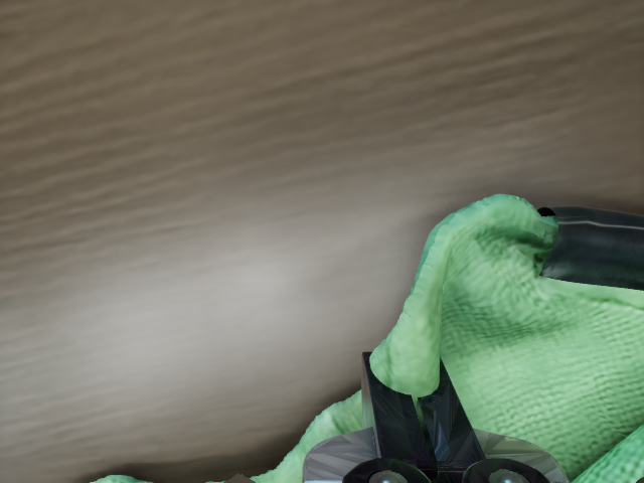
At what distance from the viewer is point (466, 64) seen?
110 mm

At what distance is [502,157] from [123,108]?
8.0cm

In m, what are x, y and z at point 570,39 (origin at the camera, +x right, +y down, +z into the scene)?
(0.050, -0.041, 0.108)

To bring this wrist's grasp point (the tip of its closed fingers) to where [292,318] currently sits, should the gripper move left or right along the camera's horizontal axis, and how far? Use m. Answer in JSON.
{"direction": "left", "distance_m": 0.023}

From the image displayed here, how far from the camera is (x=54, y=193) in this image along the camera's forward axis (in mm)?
117

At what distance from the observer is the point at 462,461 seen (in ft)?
0.251

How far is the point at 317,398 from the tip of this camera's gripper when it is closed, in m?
0.024

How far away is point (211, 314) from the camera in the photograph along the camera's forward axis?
124 millimetres

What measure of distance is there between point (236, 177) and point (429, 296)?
50 mm

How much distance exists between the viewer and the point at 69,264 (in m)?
0.121

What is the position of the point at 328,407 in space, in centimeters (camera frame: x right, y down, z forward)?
(0.2, 4.0, 13.0)

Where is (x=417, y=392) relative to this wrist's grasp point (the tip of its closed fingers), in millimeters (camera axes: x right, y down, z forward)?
(1, -6, -21)

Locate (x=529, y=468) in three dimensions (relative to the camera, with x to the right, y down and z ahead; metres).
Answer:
(0.027, 0.030, 0.070)

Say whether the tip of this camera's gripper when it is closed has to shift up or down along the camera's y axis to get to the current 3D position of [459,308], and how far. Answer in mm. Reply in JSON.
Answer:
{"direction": "up", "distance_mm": 18}

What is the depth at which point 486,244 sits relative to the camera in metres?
0.107

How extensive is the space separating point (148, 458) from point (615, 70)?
13.8 centimetres

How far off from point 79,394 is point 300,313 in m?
0.057

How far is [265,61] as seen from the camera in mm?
109

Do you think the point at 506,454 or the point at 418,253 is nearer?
the point at 506,454

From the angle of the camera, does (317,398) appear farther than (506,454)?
Yes

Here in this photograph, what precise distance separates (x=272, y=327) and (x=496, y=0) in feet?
0.275

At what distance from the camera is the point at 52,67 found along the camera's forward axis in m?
0.110

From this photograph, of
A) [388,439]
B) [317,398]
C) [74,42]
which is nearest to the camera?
[388,439]

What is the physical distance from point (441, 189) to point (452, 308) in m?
0.026

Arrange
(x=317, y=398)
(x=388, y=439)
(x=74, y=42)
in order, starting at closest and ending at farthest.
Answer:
1. (x=388, y=439)
2. (x=74, y=42)
3. (x=317, y=398)

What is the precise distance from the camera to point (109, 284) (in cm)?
12.2
